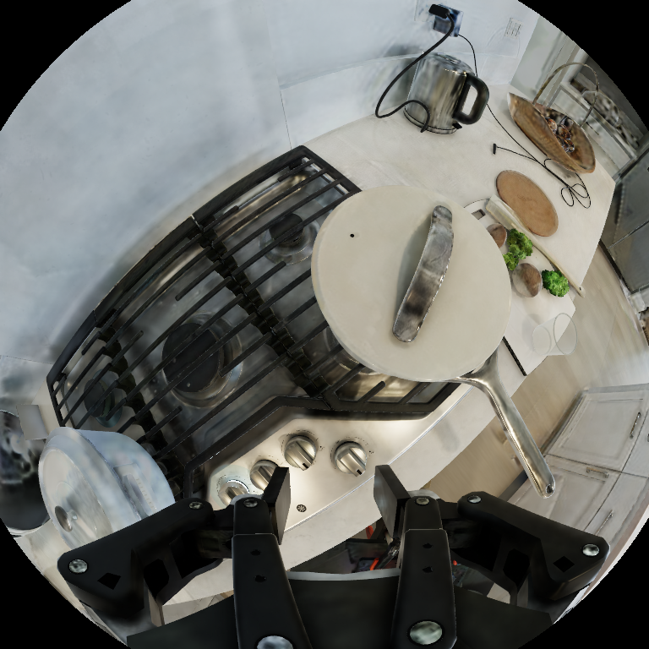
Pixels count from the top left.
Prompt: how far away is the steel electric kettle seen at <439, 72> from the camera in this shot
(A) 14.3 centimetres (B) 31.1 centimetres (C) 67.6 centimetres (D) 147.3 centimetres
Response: B

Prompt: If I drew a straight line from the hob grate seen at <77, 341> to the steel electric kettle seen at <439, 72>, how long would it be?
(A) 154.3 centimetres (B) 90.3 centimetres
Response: B

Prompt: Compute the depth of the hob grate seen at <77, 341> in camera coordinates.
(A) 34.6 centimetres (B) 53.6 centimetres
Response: A

